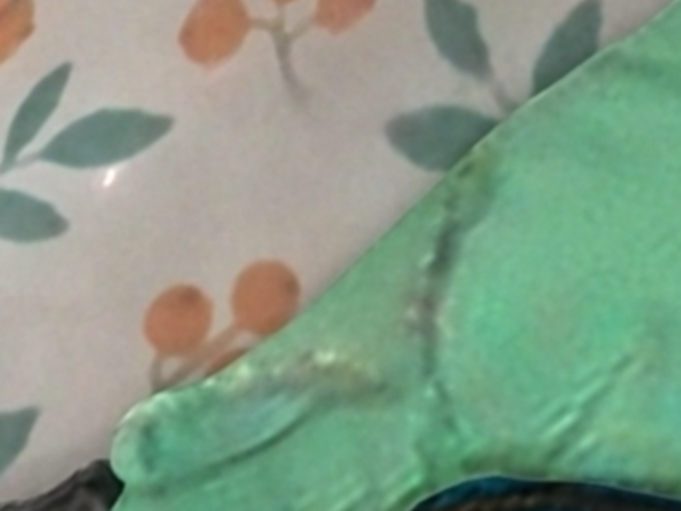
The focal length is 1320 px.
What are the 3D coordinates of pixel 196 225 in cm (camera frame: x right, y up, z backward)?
(-3.5, 0.7, -32.6)

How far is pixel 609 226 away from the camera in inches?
10.37

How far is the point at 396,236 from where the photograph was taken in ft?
0.945

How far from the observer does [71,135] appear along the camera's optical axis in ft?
1.179

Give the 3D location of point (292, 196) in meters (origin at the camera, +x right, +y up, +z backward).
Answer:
(-0.011, 0.014, -0.315)

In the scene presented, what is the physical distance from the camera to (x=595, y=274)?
0.855ft

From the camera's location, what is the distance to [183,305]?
0.318m

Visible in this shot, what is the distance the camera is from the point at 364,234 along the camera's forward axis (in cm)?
30.1

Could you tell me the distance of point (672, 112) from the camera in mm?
267

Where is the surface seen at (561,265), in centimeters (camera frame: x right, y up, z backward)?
(4.5, -0.2, -26.5)

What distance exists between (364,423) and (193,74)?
0.386 ft

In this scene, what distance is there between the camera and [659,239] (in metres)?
0.257

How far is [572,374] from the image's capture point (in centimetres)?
25.5
